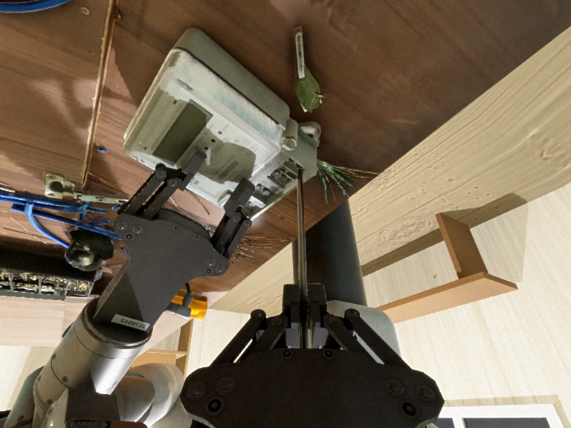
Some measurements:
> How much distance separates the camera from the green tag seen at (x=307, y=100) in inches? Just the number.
8.3
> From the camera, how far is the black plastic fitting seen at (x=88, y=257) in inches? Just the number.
16.1
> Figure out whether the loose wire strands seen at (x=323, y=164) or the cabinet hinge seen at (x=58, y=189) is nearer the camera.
loose wire strands
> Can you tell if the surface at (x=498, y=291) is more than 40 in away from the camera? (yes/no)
Yes.
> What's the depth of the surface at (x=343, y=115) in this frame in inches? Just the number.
9.8
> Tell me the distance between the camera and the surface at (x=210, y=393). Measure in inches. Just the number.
4.1
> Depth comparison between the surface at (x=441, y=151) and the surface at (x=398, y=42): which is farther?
surface at (x=441, y=151)
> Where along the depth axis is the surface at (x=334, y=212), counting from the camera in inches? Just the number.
22.7
